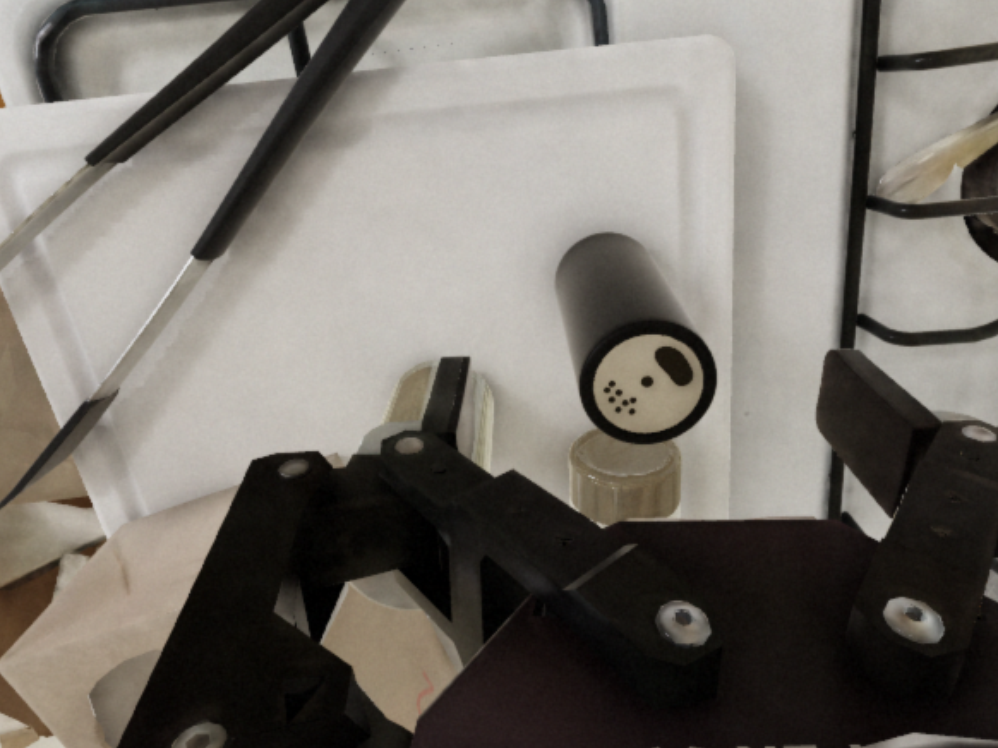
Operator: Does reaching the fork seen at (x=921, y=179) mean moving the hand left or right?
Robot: right
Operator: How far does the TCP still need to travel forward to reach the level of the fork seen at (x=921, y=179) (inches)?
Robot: 6.2 inches
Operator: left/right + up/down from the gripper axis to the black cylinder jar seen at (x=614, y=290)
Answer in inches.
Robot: left: 0.1 inches, up: 0.5 inches
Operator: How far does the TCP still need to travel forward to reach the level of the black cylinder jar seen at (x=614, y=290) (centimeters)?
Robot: 2.8 centimeters
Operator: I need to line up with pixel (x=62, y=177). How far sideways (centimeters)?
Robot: left: 19.8 centimeters
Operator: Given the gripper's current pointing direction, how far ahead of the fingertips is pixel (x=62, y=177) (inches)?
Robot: 3.6 inches
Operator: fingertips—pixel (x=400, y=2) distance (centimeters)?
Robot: 14.3 centimeters
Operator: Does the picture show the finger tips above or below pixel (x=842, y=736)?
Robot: above
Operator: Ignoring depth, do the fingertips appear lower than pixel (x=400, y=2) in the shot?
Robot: yes
